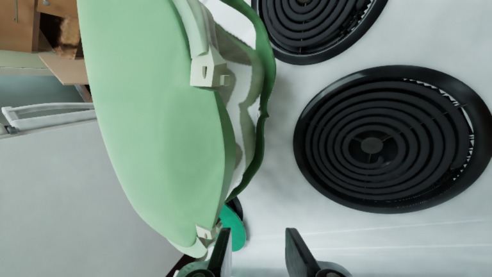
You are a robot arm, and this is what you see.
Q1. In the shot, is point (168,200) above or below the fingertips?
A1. above

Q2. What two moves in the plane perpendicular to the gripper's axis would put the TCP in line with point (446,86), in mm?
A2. 245 to the right, 138 up

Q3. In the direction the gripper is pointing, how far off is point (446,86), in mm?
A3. 93

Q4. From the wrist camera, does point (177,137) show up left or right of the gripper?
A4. left

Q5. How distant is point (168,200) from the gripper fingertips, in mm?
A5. 89

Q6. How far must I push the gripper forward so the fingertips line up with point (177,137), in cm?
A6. 1.1

